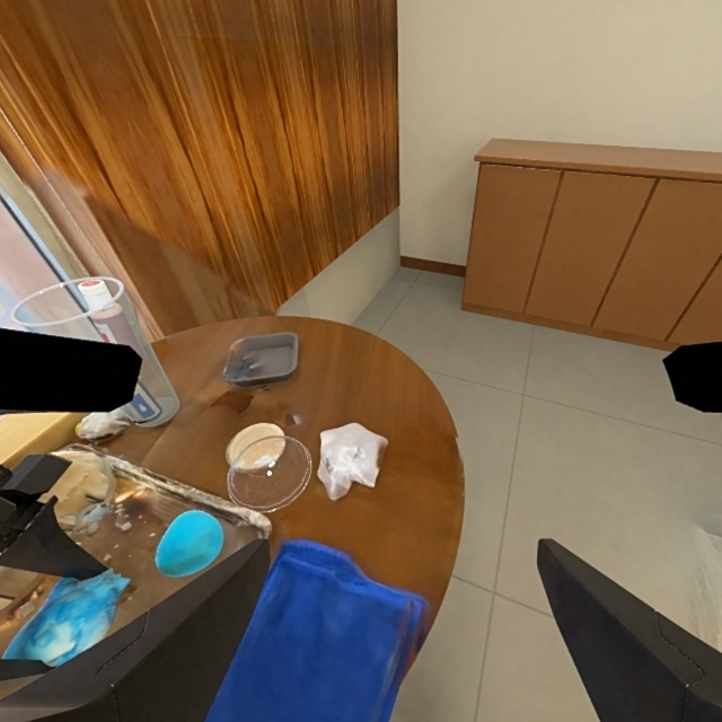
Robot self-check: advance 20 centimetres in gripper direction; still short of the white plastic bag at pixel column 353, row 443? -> Yes
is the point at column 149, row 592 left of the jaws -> Yes
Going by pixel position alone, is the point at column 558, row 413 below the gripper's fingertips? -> No
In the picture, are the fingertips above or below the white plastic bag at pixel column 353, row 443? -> Below
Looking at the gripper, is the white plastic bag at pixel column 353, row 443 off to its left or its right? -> left
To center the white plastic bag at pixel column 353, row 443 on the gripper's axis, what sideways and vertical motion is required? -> Left: 6.5 centimetres, down: 8.5 centimetres
